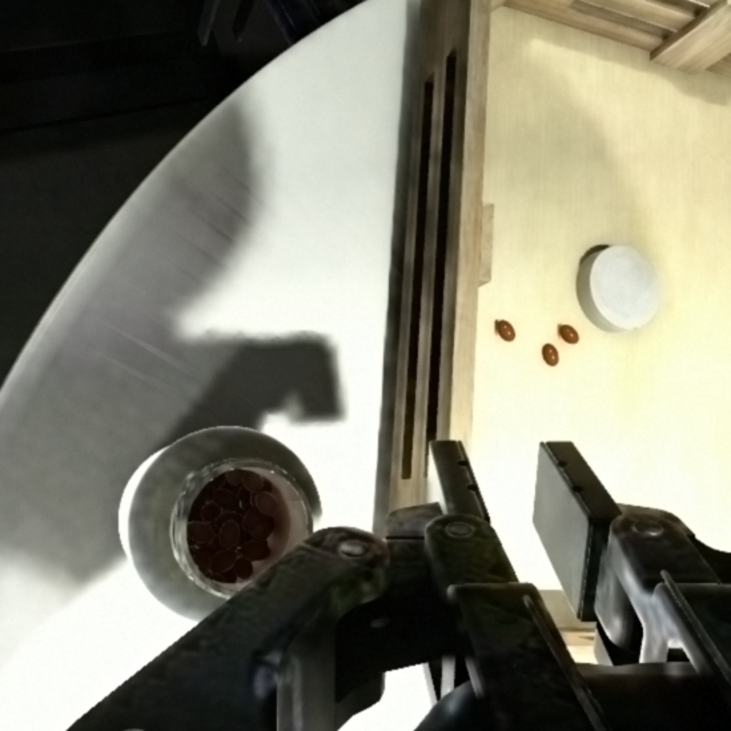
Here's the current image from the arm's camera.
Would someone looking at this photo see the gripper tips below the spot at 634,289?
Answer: Yes.
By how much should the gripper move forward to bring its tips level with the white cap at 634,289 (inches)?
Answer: 7.3 inches.
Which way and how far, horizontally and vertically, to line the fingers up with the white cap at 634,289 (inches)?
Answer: Right: 3.9 inches / up: 0.3 inches.
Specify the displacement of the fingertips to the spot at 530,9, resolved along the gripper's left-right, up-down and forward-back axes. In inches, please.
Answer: Right: 2.2 inches / up: 5.2 inches / forward: 9.4 inches.
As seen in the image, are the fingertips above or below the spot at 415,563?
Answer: Above.
